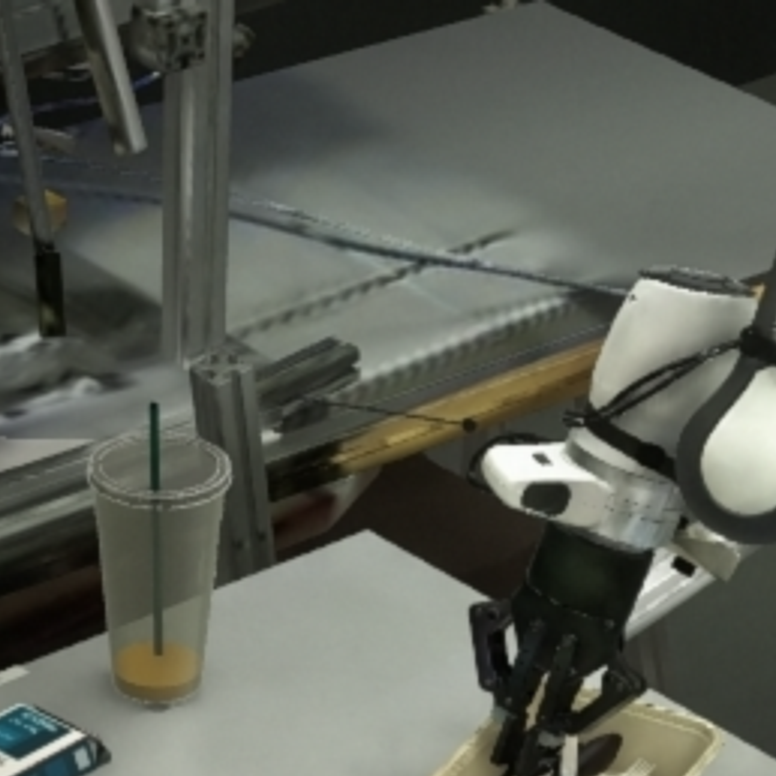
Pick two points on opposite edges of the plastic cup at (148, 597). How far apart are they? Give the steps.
True span: about 7.3 cm
Edge pixels: (105, 596), (213, 599)
Apparent span = sqrt((213 - 105)^2 + (599 - 596)^2) = 108 px
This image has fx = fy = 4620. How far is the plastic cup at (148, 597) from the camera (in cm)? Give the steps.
Distance from the camera = focal length * true span / apparent span = 4620 * 7.3 / 108 = 312.3 cm
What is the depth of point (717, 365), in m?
2.984
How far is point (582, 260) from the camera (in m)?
3.912
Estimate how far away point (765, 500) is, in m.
2.893
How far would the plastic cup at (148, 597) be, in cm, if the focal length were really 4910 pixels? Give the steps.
Distance from the camera = focal length * true span / apparent span = 4910 * 7.3 / 108 = 331.9 cm
